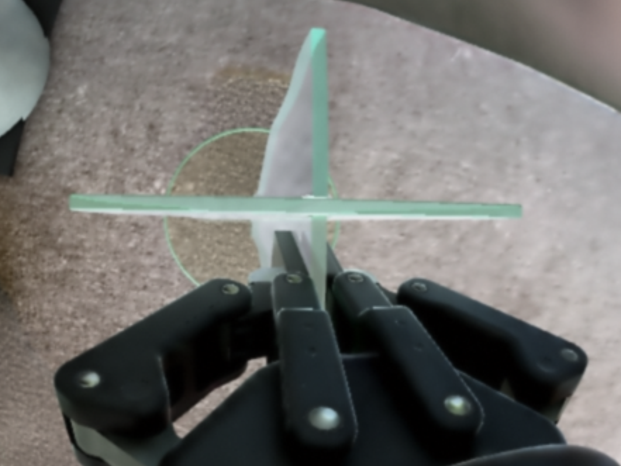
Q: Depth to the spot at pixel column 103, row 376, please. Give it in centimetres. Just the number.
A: 7.9
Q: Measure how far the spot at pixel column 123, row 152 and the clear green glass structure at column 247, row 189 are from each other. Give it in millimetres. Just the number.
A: 105
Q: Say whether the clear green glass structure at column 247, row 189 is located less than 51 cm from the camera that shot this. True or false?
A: true
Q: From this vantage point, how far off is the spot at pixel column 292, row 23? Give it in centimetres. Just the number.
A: 35.4
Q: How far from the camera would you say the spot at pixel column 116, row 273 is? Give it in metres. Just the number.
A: 0.330
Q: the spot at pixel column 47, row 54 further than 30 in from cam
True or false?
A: false
